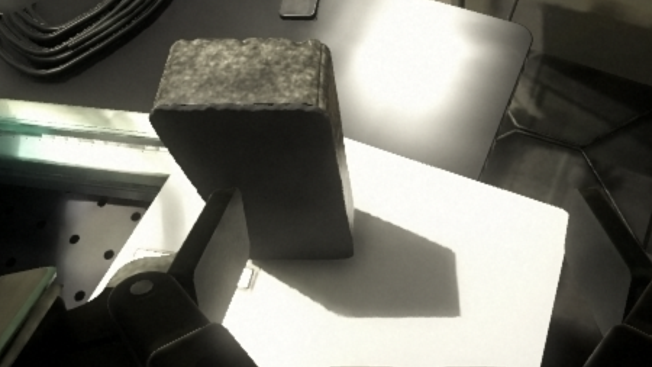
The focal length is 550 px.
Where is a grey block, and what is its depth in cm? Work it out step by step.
Pixel: (303, 199)
Edge pixels: (169, 151), (344, 147)
Size in pixels = sqrt((344 - 169)^2 + (151 - 147)^2) = 175 px
True size: about 5.8 cm
Distance from the camera = focal length * true size / size in pixels = 550 * 5.8 / 175 = 18.2 cm
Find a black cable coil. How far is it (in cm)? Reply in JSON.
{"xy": [97, 23], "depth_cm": 40.5}
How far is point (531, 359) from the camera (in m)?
0.237
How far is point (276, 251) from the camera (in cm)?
25.0
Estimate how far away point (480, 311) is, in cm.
24.8
